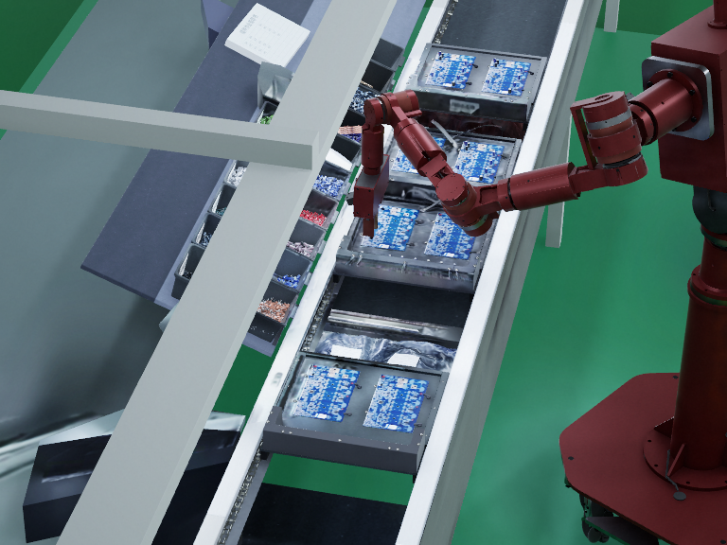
depth of the dark grey tray at pixel 337,436 (m) = 3.89
pixel 475,276 range from camera (m) = 4.37
pixel 706,417 camera depth (m) = 4.67
pixel 305,104-pixel 377,173 closer to camera = pixel 305,104
